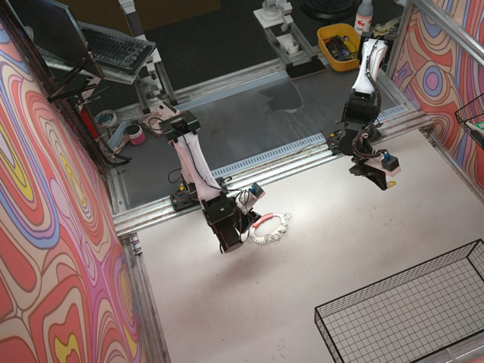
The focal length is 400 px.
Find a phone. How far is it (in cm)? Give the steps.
Pixel: (301, 72)
Edges: (287, 74), (323, 64)
Size in pixels = sqrt((323 - 287)^2 + (74 - 64)^2) = 37 px
True size ≈ 16.6 cm
Distance = focal length * true size / size in pixels = 400 * 16.6 / 37 = 179.5 cm
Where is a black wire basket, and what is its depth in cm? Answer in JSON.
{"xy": [315, 310], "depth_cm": 74.0}
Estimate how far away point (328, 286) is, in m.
1.209
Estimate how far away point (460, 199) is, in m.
1.332
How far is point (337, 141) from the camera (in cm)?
148.9
